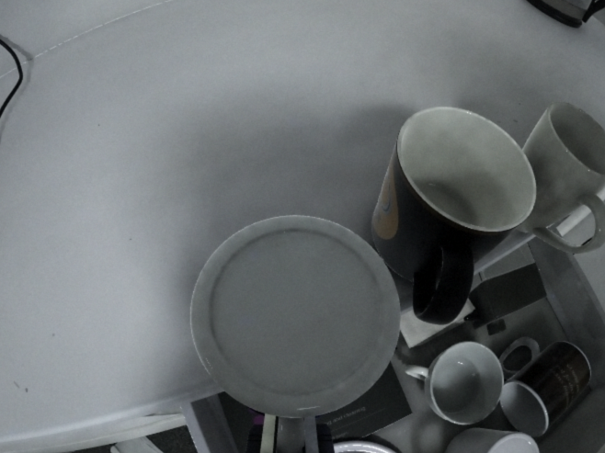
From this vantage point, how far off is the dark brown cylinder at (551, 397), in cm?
Roughly 28.1 cm from the viewpoint.
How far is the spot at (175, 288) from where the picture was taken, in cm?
23.2 cm, roughly.
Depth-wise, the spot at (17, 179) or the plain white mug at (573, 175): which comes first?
The plain white mug at (573, 175) is nearer the lens.
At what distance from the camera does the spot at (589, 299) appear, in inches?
Approximately 14.0 in.
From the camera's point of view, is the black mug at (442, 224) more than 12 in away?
No.
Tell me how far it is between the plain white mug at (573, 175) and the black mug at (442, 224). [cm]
About 11.1 cm, straight-line.
